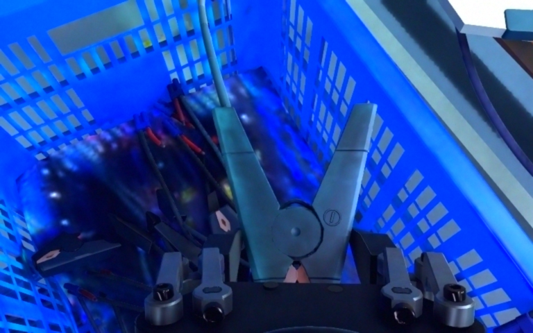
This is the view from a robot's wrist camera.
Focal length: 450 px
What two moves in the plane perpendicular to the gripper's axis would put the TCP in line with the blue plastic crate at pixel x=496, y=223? Right 157 mm and down 26 mm.
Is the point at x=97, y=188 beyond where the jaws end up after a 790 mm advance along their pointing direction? No.
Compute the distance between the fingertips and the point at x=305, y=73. ~343 mm.
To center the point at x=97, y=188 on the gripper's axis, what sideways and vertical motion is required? Left 249 mm and down 52 mm.
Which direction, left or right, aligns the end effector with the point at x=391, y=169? Right.
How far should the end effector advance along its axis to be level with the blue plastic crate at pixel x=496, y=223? ~111 mm.
